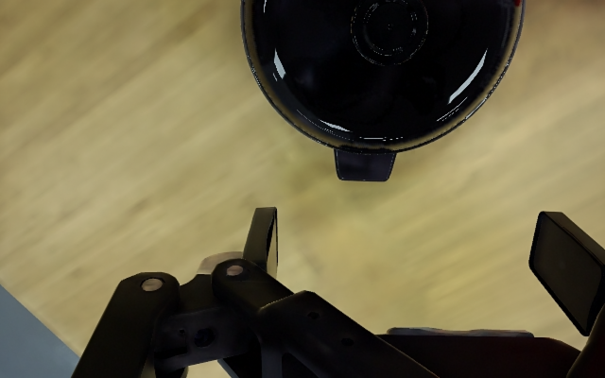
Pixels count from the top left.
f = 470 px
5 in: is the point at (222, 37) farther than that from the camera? Yep
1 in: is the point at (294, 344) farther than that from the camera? Yep
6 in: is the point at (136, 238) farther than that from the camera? Yep
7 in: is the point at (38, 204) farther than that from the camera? Yep
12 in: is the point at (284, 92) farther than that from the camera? Nope
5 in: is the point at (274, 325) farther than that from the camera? Nope
